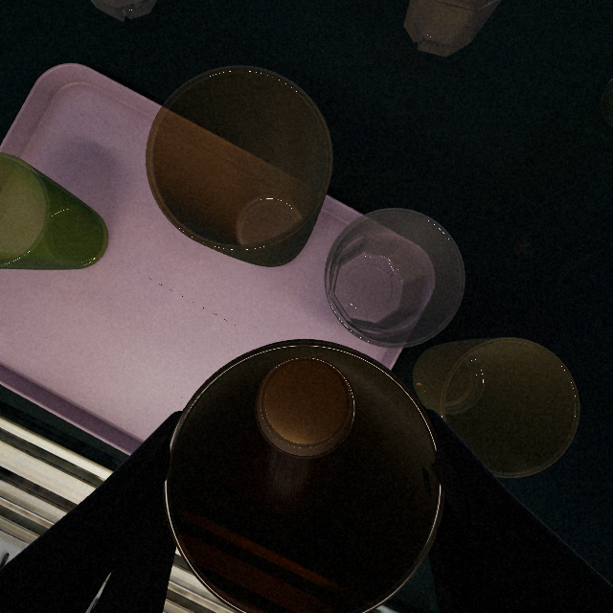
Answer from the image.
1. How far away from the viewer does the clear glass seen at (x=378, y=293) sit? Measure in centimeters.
Approximately 27.3 cm
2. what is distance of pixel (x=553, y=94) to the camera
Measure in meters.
Approximately 0.287 m
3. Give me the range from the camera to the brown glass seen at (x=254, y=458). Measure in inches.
Approximately 5.4 in
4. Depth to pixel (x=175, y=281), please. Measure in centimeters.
Approximately 28.1 cm
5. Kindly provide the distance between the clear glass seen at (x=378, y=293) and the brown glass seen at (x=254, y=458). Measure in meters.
Approximately 0.176 m
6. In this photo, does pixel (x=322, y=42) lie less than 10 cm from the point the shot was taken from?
No
